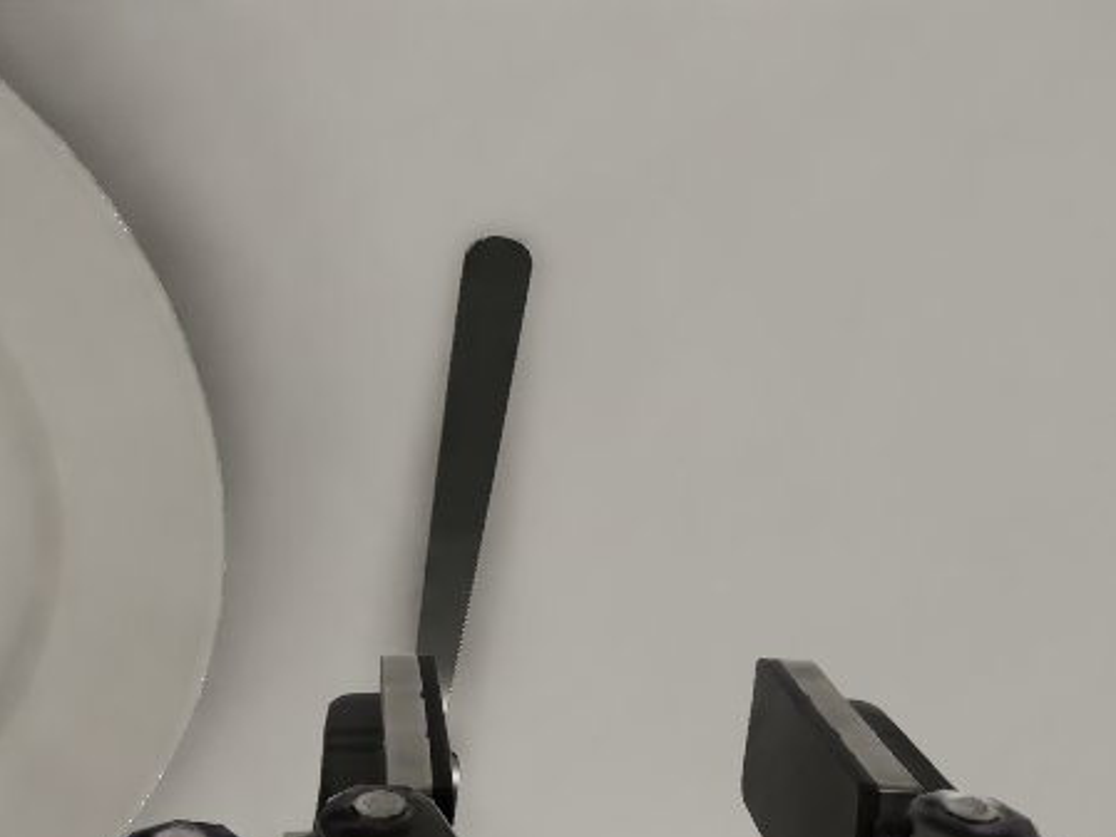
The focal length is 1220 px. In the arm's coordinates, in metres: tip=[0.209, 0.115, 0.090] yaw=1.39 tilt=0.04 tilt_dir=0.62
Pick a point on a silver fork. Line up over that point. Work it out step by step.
Silver fork: at (446, 589)
Spot straight below the gripper: (475, 448)
Offset right in the image ~ -0.007 m
Offset up in the image ~ -0.035 m
Image right, in the arm's axes = (cos(yaw), sin(yaw)) = (cos(1.39), sin(1.39)) = (0.180, 0.984)
Image up, in the arm's axes = (-sin(yaw), cos(yaw)) = (-0.984, 0.180)
Move = offset right * image right + offset up * image up = -0.007 * (0.180, 0.984) + (-0.035) * (-0.984, 0.180) = (0.033, -0.013) m
New position = tip + move = (0.209, 0.115) + (0.033, -0.013) = (0.242, 0.102) m
Distance to move = sqrt(0.033**2 + (-0.013)**2) = 0.035 m
Lined up before moving (within 0.02 m)? 0.035 >= 0.02, so no
